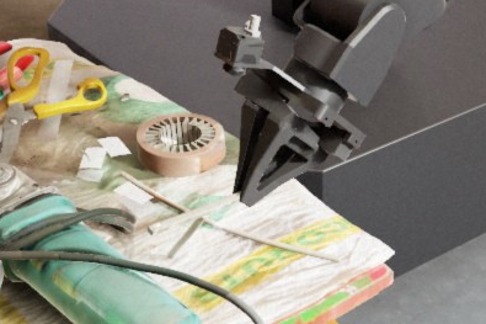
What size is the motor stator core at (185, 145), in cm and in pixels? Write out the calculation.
Physical size ~ 8.9 cm
Opposite edges: (136, 145), (225, 145)
Size in the image = 225 - 136 = 89 px
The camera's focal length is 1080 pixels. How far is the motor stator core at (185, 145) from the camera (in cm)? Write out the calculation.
Distance from the camera = focal length * physical size / size in the image = 1080 * 8.9 / 89 = 108.0 cm
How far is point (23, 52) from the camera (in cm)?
121.8
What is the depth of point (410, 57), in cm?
145.5
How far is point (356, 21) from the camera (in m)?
0.85
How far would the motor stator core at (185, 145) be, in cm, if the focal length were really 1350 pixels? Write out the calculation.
Distance from the camera = focal length * physical size / size in the image = 1350 * 8.9 / 89 = 135.0 cm
